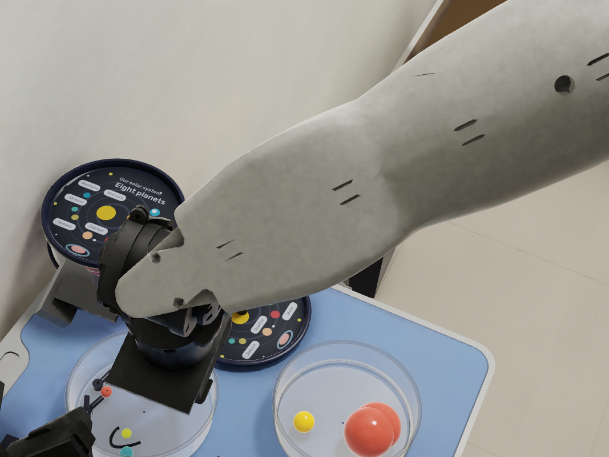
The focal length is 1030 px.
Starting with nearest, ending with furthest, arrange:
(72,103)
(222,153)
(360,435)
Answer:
(360,435)
(72,103)
(222,153)

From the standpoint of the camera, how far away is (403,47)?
216.1cm

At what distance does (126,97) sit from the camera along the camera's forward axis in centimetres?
99.2

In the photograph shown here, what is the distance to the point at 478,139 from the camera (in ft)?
1.799

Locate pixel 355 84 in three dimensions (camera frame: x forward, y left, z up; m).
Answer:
(1.876, -0.093, 0.262)

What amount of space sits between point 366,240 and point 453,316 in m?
1.353

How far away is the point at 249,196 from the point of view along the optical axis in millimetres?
578

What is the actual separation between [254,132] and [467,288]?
691mm

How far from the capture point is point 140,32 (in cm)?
96.5

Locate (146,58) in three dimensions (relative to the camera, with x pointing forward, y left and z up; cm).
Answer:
(100.0, 15.4, 16.5)

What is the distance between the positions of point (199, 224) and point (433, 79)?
0.154 m

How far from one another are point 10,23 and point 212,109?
0.482m

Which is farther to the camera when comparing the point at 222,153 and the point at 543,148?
the point at 222,153

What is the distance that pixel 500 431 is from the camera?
174.7 centimetres

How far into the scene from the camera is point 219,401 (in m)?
0.876

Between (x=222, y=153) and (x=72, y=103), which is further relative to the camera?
(x=222, y=153)

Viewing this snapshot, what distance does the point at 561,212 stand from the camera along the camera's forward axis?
6.852ft

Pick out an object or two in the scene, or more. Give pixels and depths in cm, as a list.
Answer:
- red planet ball (374, 430): 82.2 cm
